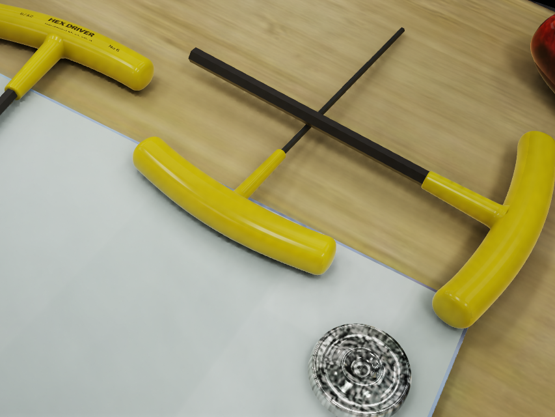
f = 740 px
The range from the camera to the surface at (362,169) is 292 mm.
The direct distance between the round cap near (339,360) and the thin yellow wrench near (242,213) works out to 58 mm.
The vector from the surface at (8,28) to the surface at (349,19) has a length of 151 mm.
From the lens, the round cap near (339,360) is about 229 mm away.
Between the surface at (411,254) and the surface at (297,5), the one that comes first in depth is the surface at (411,254).
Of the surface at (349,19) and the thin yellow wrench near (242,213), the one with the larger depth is the surface at (349,19).
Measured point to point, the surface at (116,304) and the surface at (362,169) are 111 mm apart.
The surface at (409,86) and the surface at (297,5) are 70 mm apart.
